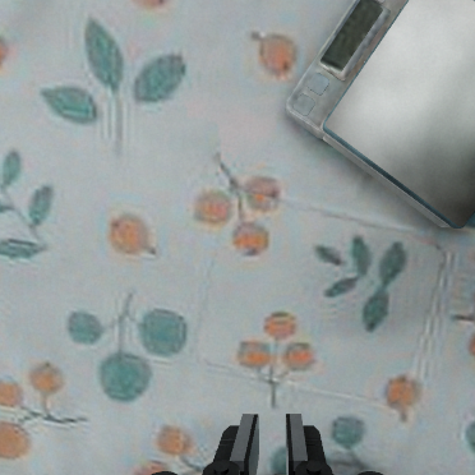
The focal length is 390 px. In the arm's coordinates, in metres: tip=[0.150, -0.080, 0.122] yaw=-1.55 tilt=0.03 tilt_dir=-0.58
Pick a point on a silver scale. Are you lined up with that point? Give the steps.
Silver scale: at (438, 127)
Spot straight below the gripper: (273, 371)
Error right in the image ≈ 0.090 m
Error up in the image ≈ 0.143 m
Image right, in the arm's axes = (cos(yaw), sin(yaw)) = (cos(-1.55), sin(-1.55)) = (0.021, -1.000)
Image up, in the arm's axes = (-sin(yaw), cos(yaw)) = (1.000, 0.021)
Move = error right × image right + error up × image up = 0.090 × (0.021, -1.000) + 0.143 × (1.000, 0.021) = (0.145, -0.087) m
Target = tip + move = (0.150, -0.080) + (0.145, -0.087) = (0.295, -0.167) m
Length of the move = √(0.145² + (-0.087)²) = 0.169 m
Lined up (within 0.02 m)? 0.169 ≥ 0.02, so no
